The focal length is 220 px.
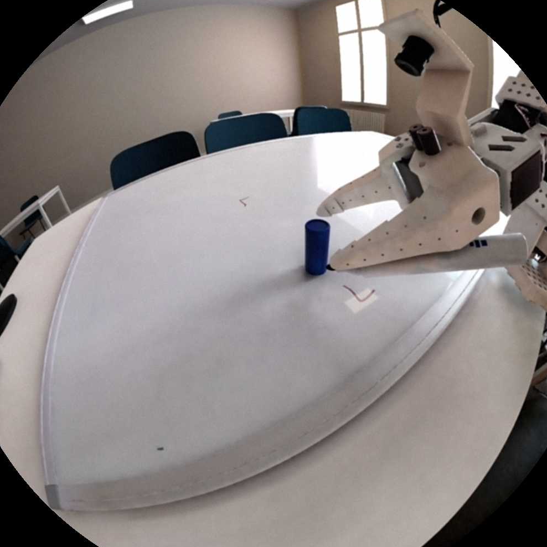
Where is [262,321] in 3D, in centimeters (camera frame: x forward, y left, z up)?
(13.3, 0.7, -2.9)

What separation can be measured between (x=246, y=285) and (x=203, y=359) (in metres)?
0.06

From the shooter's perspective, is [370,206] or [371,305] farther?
[370,206]

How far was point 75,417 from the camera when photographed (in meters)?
0.08

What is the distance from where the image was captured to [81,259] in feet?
0.71

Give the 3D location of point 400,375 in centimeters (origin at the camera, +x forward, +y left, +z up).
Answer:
(9.6, -6.7, -5.3)

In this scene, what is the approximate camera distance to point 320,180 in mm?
294

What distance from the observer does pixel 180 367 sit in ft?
0.37

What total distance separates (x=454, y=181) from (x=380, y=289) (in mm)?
89

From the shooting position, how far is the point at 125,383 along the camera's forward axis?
0.10m

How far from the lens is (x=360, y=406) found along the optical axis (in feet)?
0.29

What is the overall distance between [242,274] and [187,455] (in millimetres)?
126

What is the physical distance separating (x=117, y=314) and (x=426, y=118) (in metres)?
0.25

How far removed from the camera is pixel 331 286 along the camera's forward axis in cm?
14.9

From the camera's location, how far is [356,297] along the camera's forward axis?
0.457 ft

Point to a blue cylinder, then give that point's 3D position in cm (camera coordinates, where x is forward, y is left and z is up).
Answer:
(316, 235), at (13.3, -2.6, 2.4)

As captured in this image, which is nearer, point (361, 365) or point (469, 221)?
point (469, 221)

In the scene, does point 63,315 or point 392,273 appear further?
point 63,315
